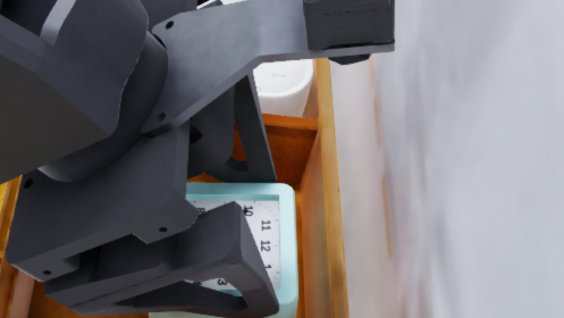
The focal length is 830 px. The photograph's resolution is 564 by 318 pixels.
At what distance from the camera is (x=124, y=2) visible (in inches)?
9.26

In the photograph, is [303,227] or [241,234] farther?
[303,227]

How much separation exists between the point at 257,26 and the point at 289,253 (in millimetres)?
118

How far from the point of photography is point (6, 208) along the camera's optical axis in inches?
30.09

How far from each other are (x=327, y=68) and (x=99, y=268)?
17.4cm

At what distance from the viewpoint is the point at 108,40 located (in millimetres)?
227

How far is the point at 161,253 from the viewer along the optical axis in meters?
0.252

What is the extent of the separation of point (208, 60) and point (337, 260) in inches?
4.56

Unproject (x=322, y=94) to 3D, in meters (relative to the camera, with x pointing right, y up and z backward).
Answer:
(0.019, 0.030, -0.385)

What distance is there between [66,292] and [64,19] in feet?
0.303

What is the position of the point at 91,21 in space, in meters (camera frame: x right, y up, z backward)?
(-0.051, 0.037, -0.223)

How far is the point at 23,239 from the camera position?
25.5 cm

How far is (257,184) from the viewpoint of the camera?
354 millimetres

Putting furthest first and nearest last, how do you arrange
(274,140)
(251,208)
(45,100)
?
(274,140), (251,208), (45,100)

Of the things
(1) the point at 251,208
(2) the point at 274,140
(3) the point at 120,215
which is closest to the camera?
(3) the point at 120,215

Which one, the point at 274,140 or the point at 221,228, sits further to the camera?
the point at 274,140

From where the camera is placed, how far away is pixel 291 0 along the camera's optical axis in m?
0.250

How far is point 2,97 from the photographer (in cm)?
21.1

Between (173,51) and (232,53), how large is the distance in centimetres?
2.6

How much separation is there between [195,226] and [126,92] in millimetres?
48

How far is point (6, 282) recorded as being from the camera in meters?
0.297

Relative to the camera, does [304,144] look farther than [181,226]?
Yes

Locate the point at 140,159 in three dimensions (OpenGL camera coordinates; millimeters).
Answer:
(-42, 0, -245)
